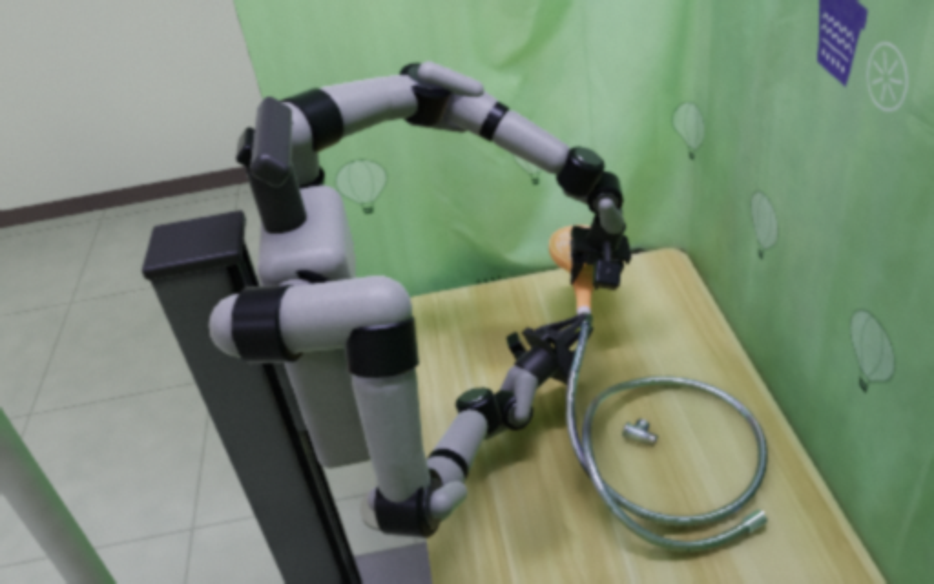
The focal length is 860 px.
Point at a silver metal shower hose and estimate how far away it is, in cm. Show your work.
Pixel: (602, 488)
Opposite edges: (565, 408), (751, 498)
Apparent size = sqrt((751 - 565)**2 + (498 - 408)**2) = 207 px
True size ~ 30.6 cm
Depth = focal length * true size / apparent size = 860 * 30.6 / 207 = 127.1 cm
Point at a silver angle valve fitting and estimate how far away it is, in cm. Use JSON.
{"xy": [639, 433], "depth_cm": 139.9}
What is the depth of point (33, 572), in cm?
228.4
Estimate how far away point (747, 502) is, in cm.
128.5
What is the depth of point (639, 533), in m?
1.228
